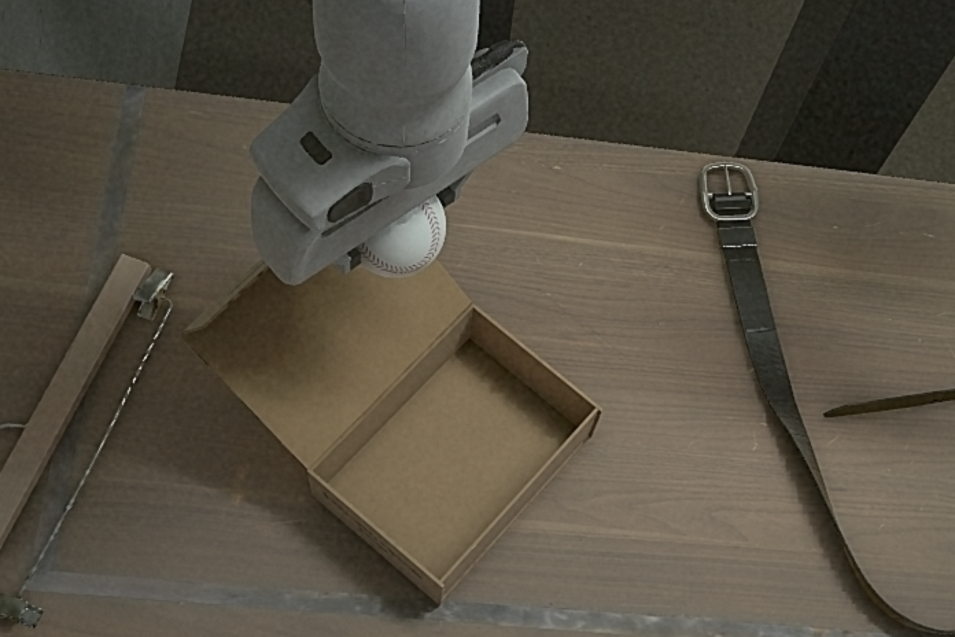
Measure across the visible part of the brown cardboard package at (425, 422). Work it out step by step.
Actual size ≈ 29.2 cm
Edge pixels: (252, 267), (523, 511)
Apparent size = √((523 − 252)² + (511 − 267)²) = 365 px
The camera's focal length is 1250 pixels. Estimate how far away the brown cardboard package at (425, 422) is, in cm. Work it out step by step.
Distance from the camera = focal length × actual size / apparent size = 1250 × 29.2 / 365 = 100.0 cm
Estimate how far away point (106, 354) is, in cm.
109.5
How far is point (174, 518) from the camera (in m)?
1.053
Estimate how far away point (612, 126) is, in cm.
224.3
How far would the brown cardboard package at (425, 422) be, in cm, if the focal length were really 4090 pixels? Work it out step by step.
Distance from the camera = focal length × actual size / apparent size = 4090 × 29.2 / 365 = 327.2 cm
